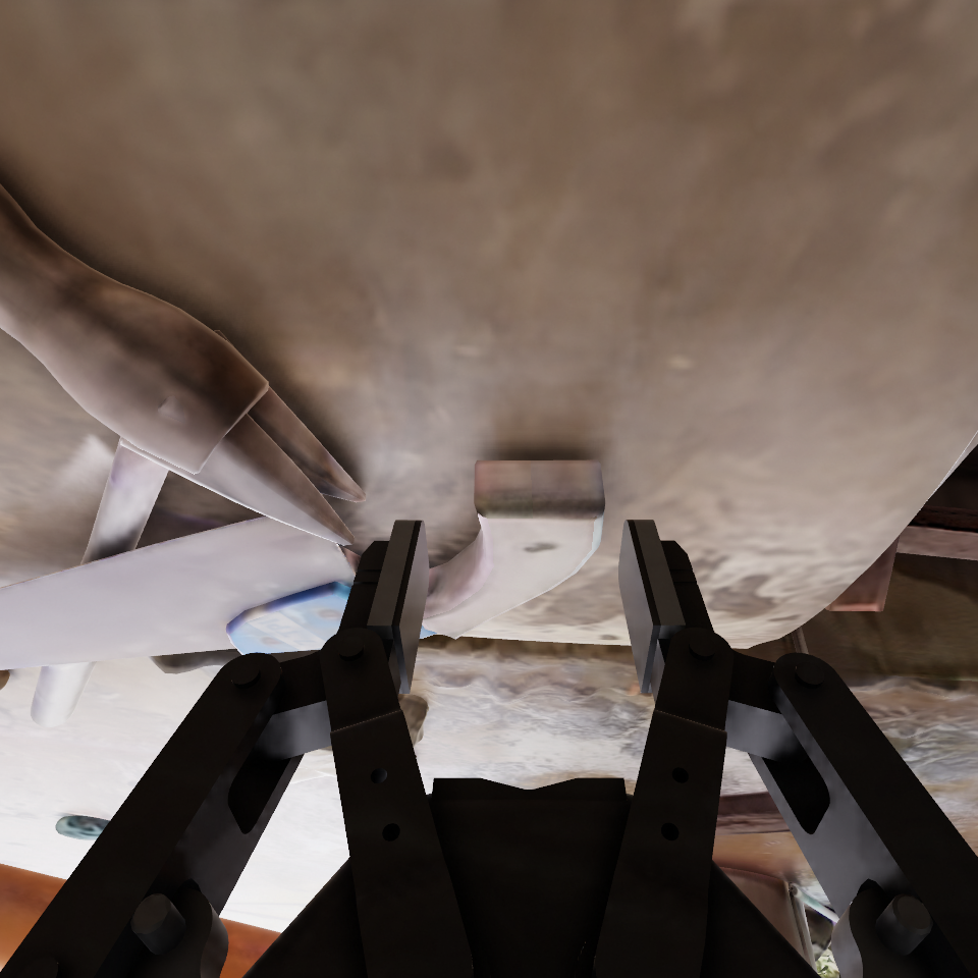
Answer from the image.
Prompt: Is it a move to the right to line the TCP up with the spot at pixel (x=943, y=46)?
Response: yes

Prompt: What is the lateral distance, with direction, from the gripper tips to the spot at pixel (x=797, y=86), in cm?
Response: 5.5 right

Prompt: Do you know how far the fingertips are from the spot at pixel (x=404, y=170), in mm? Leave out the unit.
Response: 94

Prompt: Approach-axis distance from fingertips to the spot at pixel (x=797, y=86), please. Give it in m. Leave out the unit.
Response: 0.031

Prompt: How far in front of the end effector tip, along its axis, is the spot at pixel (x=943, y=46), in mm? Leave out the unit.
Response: 31

